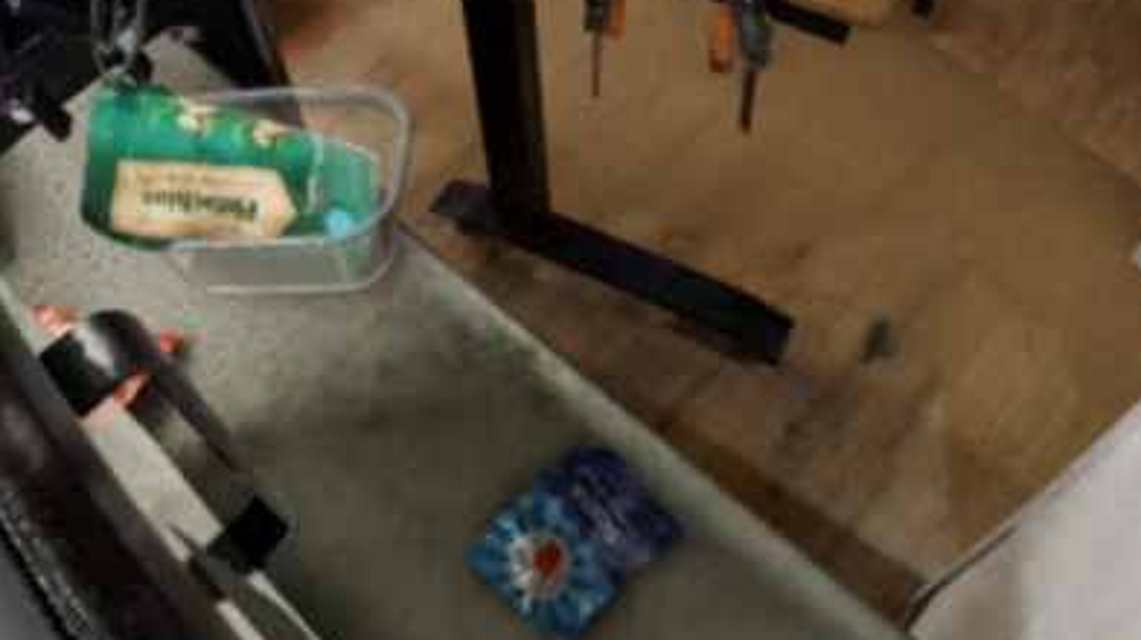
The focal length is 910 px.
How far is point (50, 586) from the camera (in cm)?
21.2
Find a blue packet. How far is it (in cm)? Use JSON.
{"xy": [580, 507], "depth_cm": 49.4}
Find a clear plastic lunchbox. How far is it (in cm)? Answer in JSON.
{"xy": [365, 117], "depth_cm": 58.2}
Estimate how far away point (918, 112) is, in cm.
187.0
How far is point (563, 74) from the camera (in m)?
1.88
